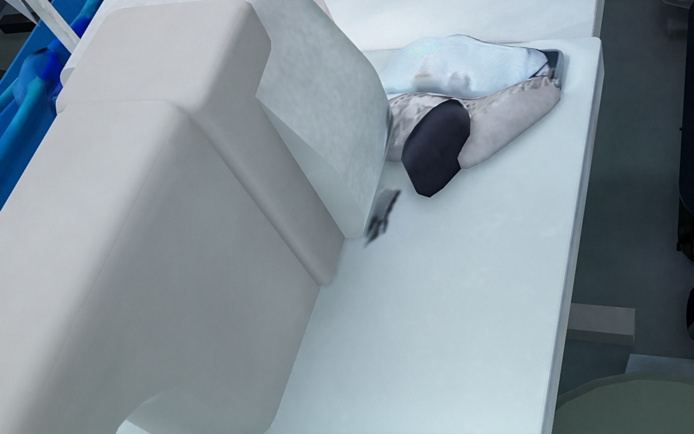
depth reading for the point at (497, 113): 58.9 cm
depth to the point at (237, 352): 47.6 cm
lens-to-point at (409, 152) distance: 57.7 cm
the point at (149, 390) depth (from camera): 40.9 cm
depth of the point at (286, 19): 48.7 cm
farther from viewpoint the point at (120, 251) vs the point at (264, 407): the point at (264, 407)
estimated 3D distance, the point at (149, 390) to the point at (264, 407): 12.1 cm
